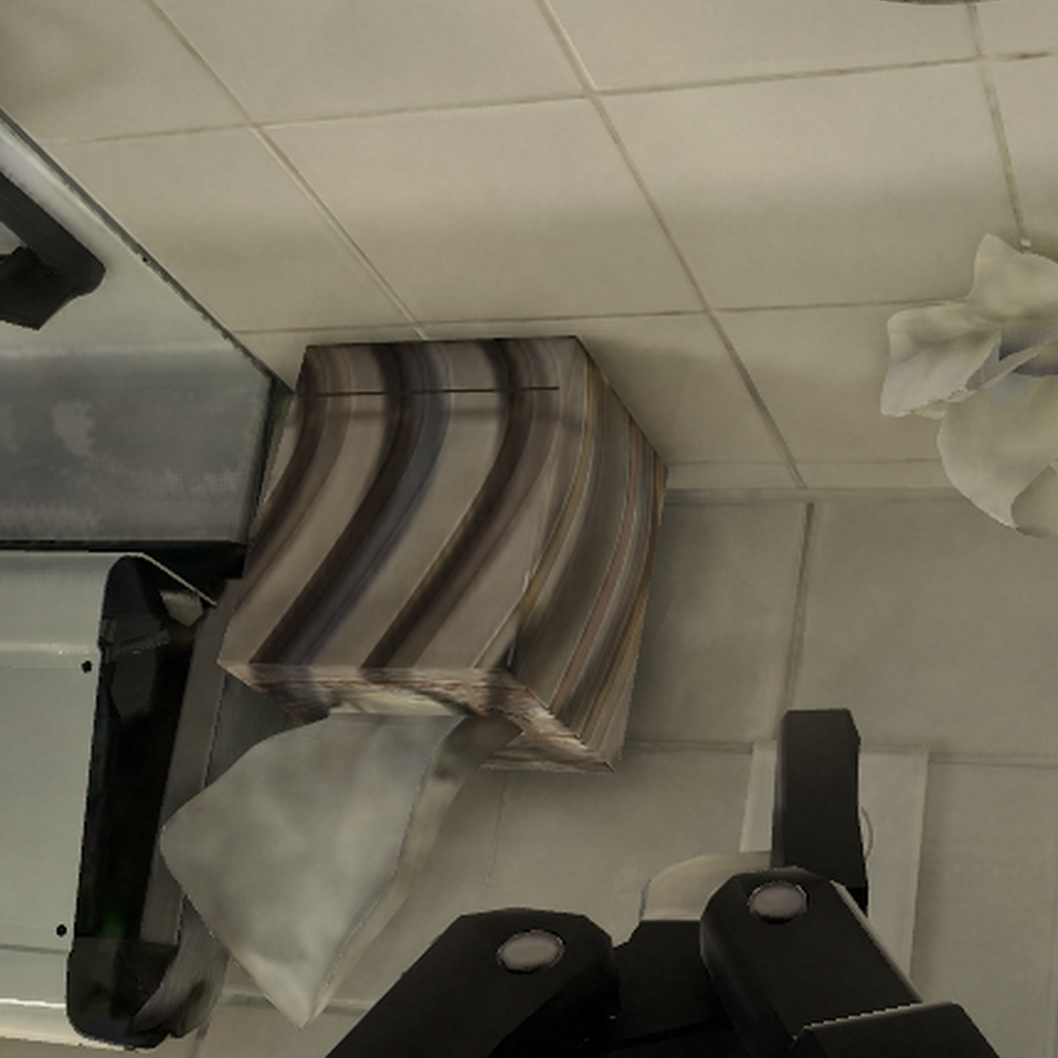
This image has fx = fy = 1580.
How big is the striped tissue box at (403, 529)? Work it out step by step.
Actual span ~ 14.7 cm
Edge pixels: (264, 505), (650, 572)
Apparent span = sqrt((650 - 264)**2 + (572 - 505)**2) = 392 px
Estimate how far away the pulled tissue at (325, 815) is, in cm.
57.6
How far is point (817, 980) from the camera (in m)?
0.107
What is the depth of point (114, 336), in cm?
64.3
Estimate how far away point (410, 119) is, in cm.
46.5
